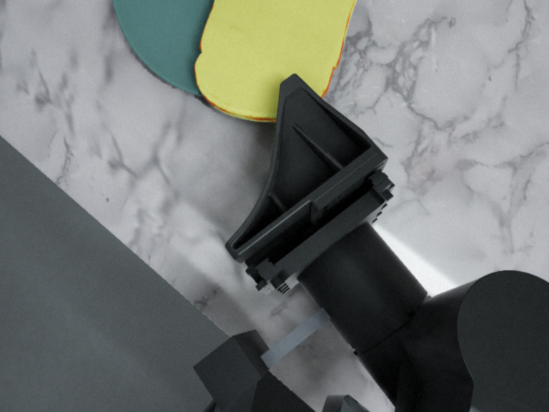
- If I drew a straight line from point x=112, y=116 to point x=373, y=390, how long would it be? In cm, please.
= 29.7
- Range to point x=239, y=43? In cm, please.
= 30.0
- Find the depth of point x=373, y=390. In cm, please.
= 32.6
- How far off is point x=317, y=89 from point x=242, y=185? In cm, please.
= 9.4
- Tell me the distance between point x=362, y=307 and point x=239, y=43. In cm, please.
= 19.9
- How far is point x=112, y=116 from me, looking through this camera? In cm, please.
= 33.6
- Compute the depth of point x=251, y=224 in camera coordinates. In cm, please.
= 22.8
